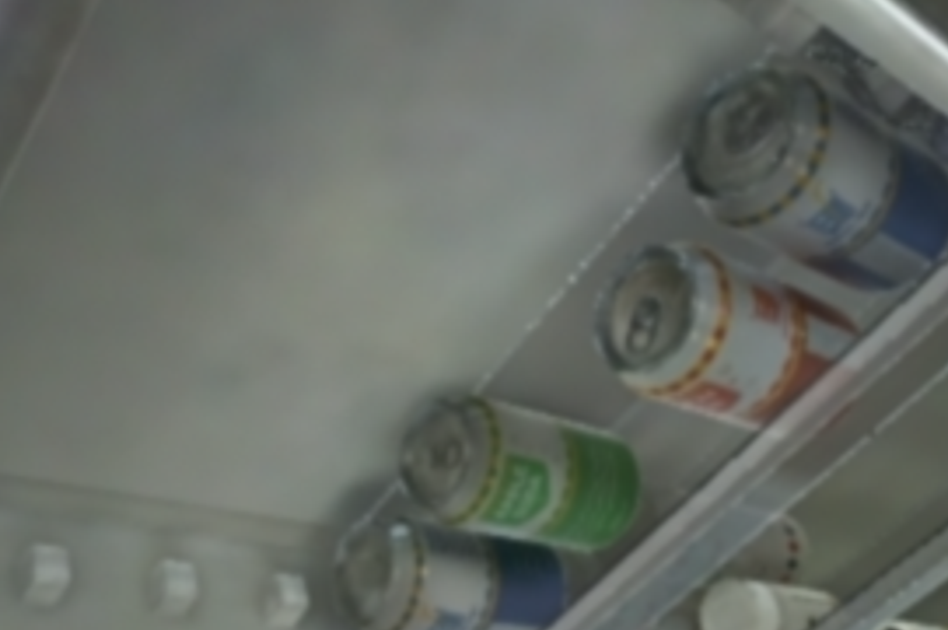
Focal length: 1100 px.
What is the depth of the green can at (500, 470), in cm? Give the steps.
Actual span ≈ 12.7 cm
Edges: (402, 444), (636, 508)
Span in the image = √((636 - 402)² + (508 - 444)²) = 243 px
Distance = focal length · actual span / span in the image = 1100 · 12.7 / 243 = 57.5 cm
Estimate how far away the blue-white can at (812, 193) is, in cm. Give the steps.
Actual span ≈ 6.4 cm
Edges: (782, 254), (856, 105)
Span in the image = √((856 - 782)² + (254 - 105)²) = 166 px
Distance = focal length · actual span / span in the image = 1100 · 6.4 / 166 = 42.4 cm
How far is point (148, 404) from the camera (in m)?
0.500
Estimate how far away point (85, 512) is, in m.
0.535
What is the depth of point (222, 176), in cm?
42.2
